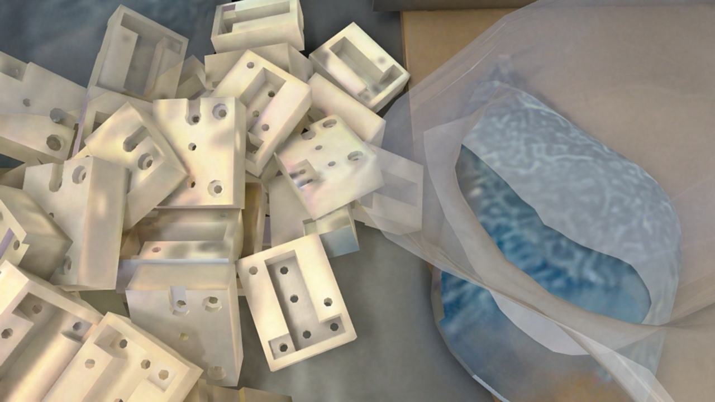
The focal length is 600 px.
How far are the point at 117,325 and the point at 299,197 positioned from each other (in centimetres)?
7.3

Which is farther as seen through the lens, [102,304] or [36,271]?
[102,304]

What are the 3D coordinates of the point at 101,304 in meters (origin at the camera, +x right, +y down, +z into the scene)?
(-0.086, 0.035, 0.199)

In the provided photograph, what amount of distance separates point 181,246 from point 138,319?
24 mm

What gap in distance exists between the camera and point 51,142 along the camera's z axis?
191 millimetres

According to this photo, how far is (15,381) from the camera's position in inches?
5.86

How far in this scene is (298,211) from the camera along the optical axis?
0.670ft

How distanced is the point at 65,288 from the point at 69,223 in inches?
0.73

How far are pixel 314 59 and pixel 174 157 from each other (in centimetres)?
8.7

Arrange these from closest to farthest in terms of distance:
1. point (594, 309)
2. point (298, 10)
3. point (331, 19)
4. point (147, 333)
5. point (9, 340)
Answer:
point (9, 340) < point (147, 333) < point (594, 309) < point (298, 10) < point (331, 19)

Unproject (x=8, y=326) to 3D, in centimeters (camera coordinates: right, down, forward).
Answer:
(-8.1, 2.9, 13.8)

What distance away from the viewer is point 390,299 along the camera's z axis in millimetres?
235

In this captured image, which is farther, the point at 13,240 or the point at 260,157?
the point at 260,157

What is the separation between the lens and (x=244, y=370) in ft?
0.738

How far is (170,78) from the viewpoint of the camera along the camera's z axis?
0.223m

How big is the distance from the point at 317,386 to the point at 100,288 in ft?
0.311

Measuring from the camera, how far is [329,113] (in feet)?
0.751

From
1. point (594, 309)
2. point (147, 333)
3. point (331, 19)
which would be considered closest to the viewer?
point (147, 333)

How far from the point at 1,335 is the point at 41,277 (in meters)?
0.019

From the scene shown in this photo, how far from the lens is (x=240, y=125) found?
0.193 metres

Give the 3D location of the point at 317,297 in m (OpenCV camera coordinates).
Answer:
(-0.012, 0.029, 0.180)

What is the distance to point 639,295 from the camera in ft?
0.689

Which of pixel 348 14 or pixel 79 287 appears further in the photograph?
pixel 348 14
